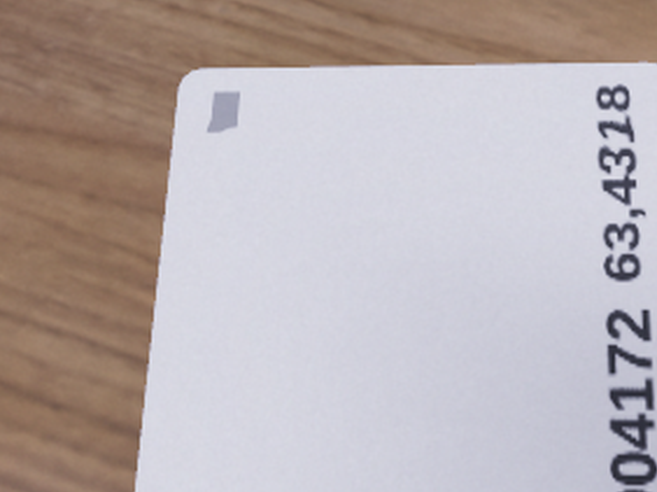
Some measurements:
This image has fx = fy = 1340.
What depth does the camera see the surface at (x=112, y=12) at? The surface at (x=112, y=12) sits 31.3 centimeters from the camera.
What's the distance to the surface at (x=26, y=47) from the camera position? The image puts the surface at (x=26, y=47) at a depth of 31.2 centimeters.
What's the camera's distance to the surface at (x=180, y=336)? The image puts the surface at (x=180, y=336) at a depth of 13.8 centimeters.
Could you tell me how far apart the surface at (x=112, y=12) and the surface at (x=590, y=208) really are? The 3D distance between the surface at (x=112, y=12) and the surface at (x=590, y=208) comes to 19.8 centimeters.
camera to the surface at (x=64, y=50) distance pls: The camera depth at the surface at (x=64, y=50) is 31.0 centimeters.
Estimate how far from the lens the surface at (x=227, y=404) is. The surface at (x=227, y=404) is at a depth of 13.4 centimeters.
